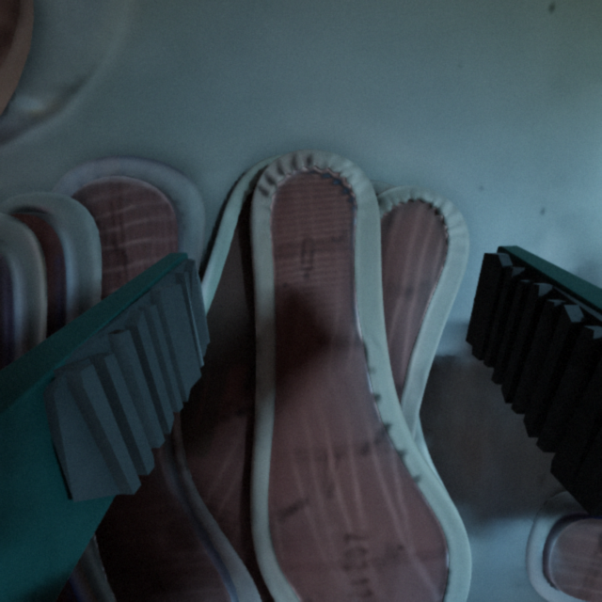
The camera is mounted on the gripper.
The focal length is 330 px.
Fingers closer to the point at <351, 367> or the pink insole located at <375, 495>? Answer: point at <351, 367>
Which way and how far, horizontally and vertically, to line the fingers up with the point at <360, 224>? (in centimetres) Answer: 1.3 right, 0.2 up
The point at <200, 444> right of the gripper? (yes/no) Answer: No.
Ignoring left-right and up-down, how far ahead of the fingers along the gripper's pointing direction is the point at <360, 224>? (in centimetres) Leave out the unit. Answer: 6.8
